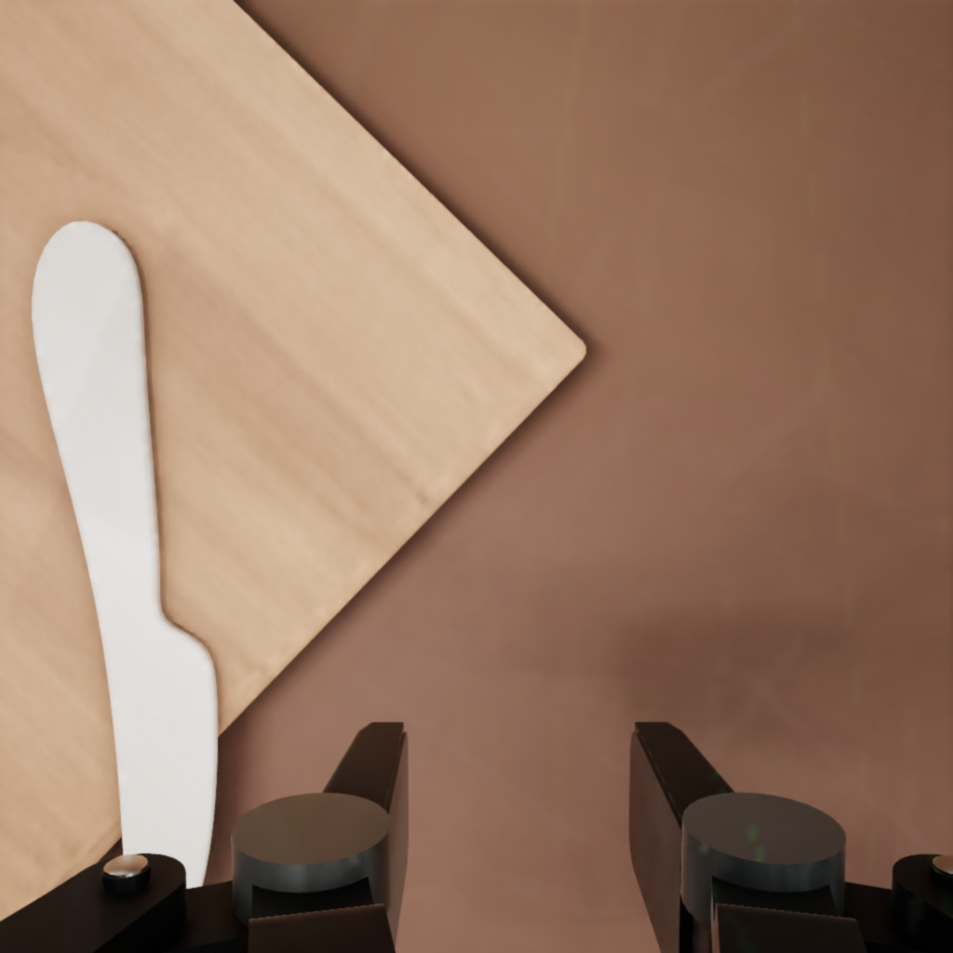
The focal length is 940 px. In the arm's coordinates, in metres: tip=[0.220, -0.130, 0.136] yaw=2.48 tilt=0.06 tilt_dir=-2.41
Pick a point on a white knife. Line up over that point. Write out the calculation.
White knife: at (90, 288)
Going straight down, the gripper lands at: (498, 657)
Error right in the picture ≈ -0.098 m
Error up in the picture ≈ 0.092 m
Picture right, in the arm's axes = (cos(yaw), sin(yaw)) = (cos(2.48), sin(2.48)) = (-0.789, 0.614)
Picture up, in the arm's axes = (-sin(yaw), cos(yaw)) = (-0.614, -0.789)
Move = error right * picture right + error up * picture up = -0.098 * (-0.789, 0.614) + 0.092 * (-0.614, -0.789) = (0.021, -0.133) m
New position = tip + move = (0.220, -0.130) + (0.021, -0.133) = (0.241, -0.263) m
Length of the move = sqrt(0.021^2 + (-0.133)^2) = 0.135 m
Already lined up (within 0.02 m)? 0.135 >= 0.02, so no
